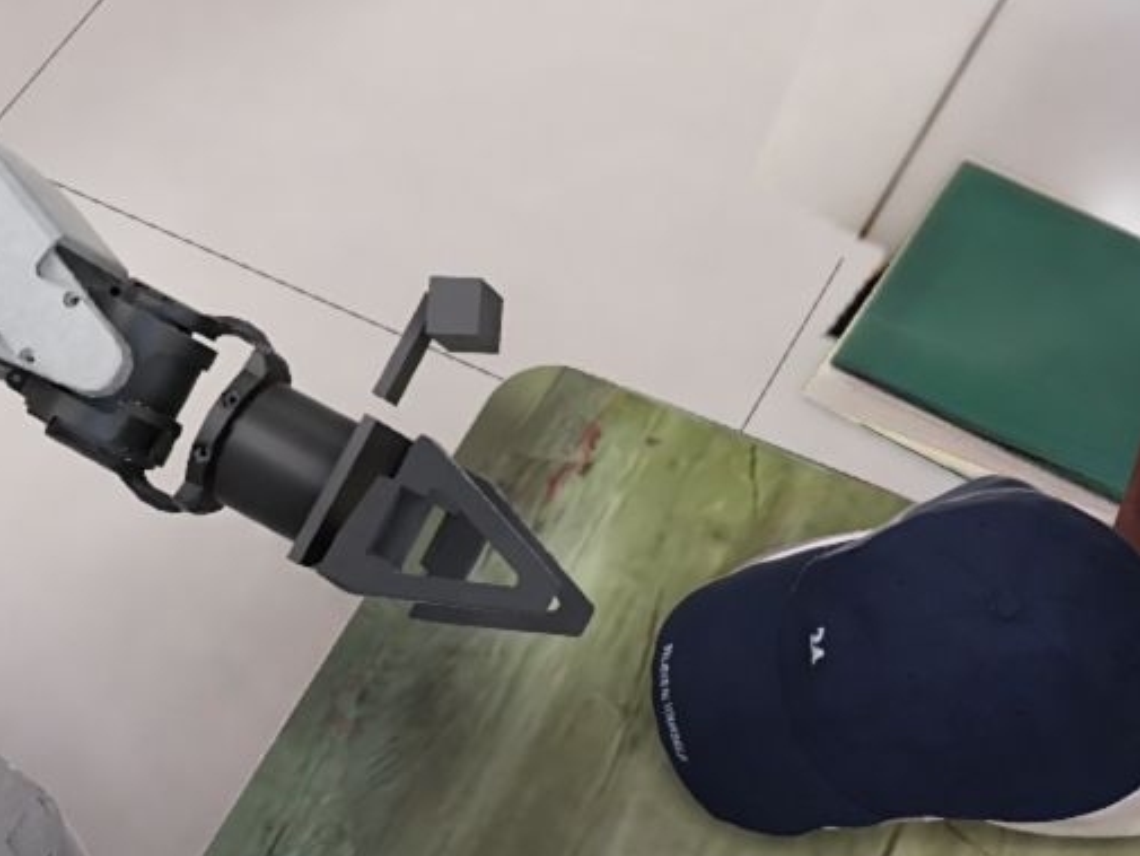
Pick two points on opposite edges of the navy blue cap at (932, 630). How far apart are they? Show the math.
Physical size ~ 17.2 cm
Edge pixels: (925, 503), (944, 819)
Size in pixels = sqrt((944 - 925)**2 + (819 - 503)**2) = 317 px
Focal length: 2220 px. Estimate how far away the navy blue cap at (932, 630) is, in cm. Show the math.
Depth = focal length * physical size / size in pixels = 2220 * 17.2 / 317 = 120.5 cm
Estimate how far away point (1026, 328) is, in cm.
201.1
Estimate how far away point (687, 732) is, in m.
1.238
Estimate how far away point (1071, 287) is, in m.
2.034
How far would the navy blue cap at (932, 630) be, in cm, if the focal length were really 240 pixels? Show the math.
Depth = focal length * physical size / size in pixels = 240 * 17.2 / 317 = 13.0 cm
